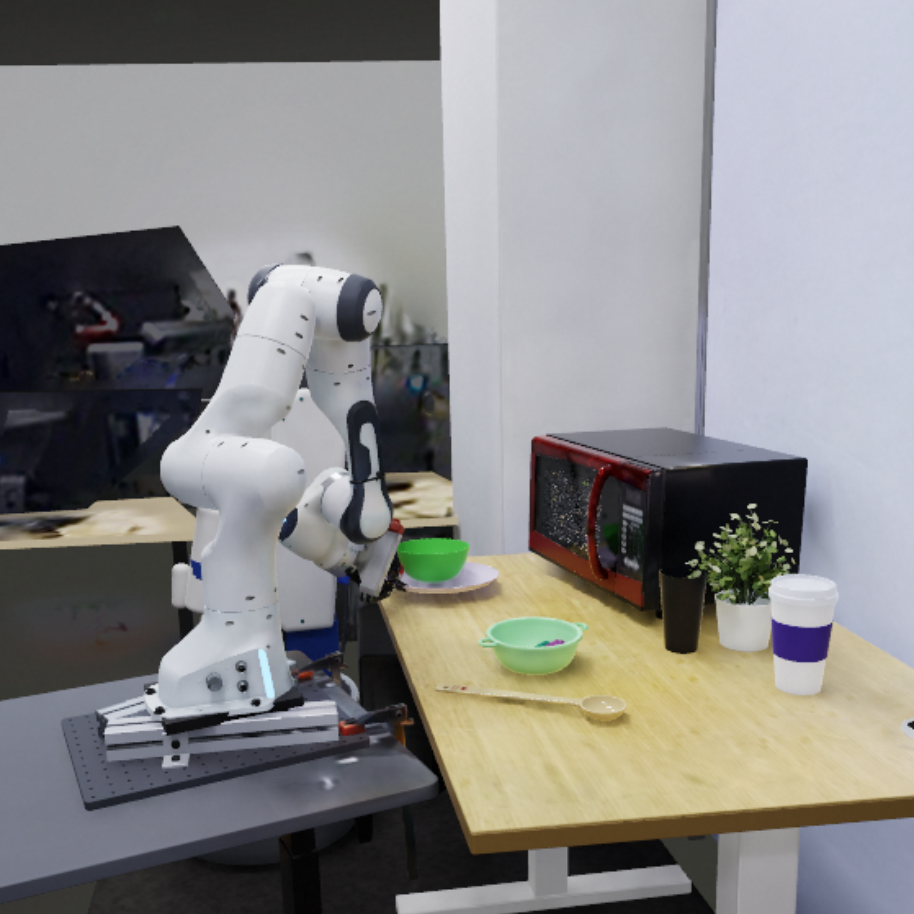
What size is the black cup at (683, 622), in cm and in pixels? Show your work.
Real span ≈ 15.0 cm
Edge pixels: (683, 565), (683, 653)
Span in pixels = 653 - 565 = 88 px
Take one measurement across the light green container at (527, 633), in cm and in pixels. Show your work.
Real span ≈ 15.7 cm
Edge pixels: (479, 639), (576, 650)
Span in pixels = √((576 - 479)² + (650 - 639)²) = 98 px
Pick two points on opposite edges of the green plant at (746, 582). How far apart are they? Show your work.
Real span ≈ 20.1 cm
Edge pixels: (725, 528), (768, 639)
Span in pixels = √((768 - 725)² + (639 - 528)²) = 119 px
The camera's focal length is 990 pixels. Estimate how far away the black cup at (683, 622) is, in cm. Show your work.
Depth = focal length · real span / span in pixels = 990 · 15.0 / 88 = 168.8 cm
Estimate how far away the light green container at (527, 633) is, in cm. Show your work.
Depth = focal length · real span / span in pixels = 990 · 15.7 / 98 = 158.6 cm
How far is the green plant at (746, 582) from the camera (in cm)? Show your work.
Depth = focal length · real span / span in pixels = 990 · 20.1 / 119 = 167.2 cm
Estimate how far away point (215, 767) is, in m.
1.379
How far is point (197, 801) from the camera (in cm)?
131.1
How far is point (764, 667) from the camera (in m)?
1.588
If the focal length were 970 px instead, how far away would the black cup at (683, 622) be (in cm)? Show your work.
Depth = focal length · real span / span in pixels = 970 · 15.0 / 88 = 165.3 cm
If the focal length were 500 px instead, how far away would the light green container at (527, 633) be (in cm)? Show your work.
Depth = focal length · real span / span in pixels = 500 · 15.7 / 98 = 80.1 cm
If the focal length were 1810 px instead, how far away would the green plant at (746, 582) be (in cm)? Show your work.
Depth = focal length · real span / span in pixels = 1810 · 20.1 / 119 = 305.7 cm
